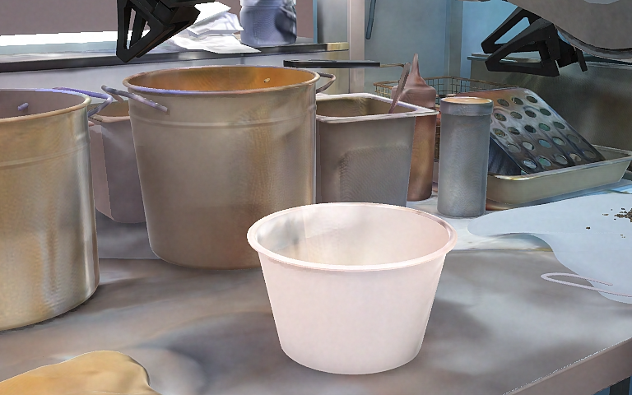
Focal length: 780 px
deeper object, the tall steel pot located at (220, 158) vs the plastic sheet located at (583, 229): The plastic sheet.
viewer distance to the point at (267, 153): 0.795 m.
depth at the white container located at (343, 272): 0.565 m.
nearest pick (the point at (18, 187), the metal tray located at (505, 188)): The point at (18, 187).
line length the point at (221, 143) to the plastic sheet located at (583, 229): 0.447 m.
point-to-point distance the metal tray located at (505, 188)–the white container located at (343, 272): 0.529 m.
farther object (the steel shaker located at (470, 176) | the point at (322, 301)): The steel shaker located at (470, 176).
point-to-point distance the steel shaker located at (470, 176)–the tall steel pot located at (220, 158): 0.350 m.
